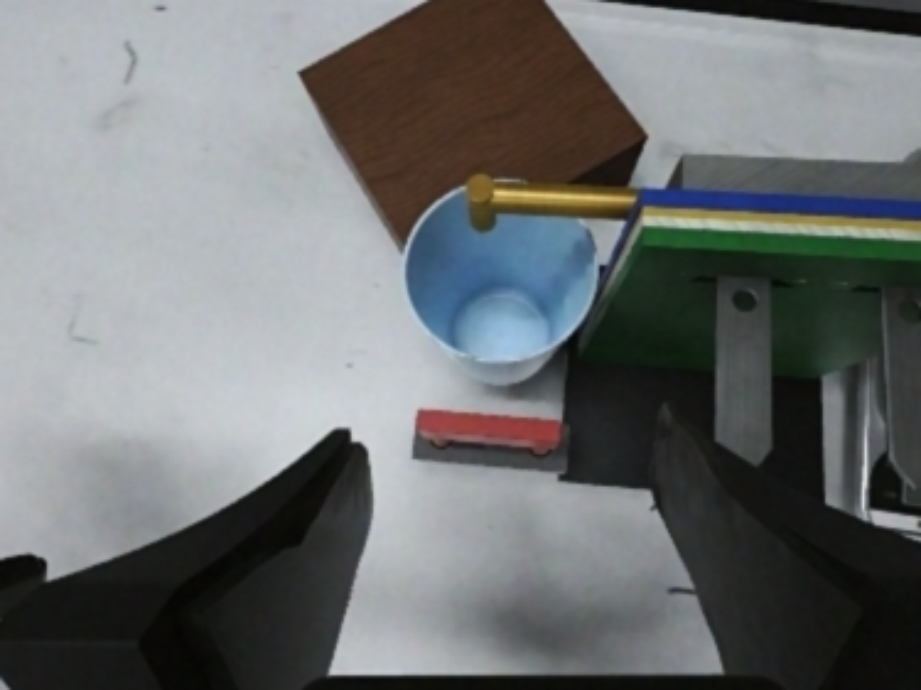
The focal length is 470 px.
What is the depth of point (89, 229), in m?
0.289
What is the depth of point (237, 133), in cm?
29.5
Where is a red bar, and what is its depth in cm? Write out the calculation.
Pixel: (467, 423)
Opposite edges: (417, 426), (559, 438)
Span in pixels = √((559 − 417)² + (438 − 426)²) = 143 px
True span ≈ 5.7 cm
Distance = focal length × true span / span in pixels = 470 × 5.7 / 143 = 18.7 cm
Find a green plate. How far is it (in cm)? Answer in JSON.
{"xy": [649, 320], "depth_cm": 18.5}
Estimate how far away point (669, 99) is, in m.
0.282
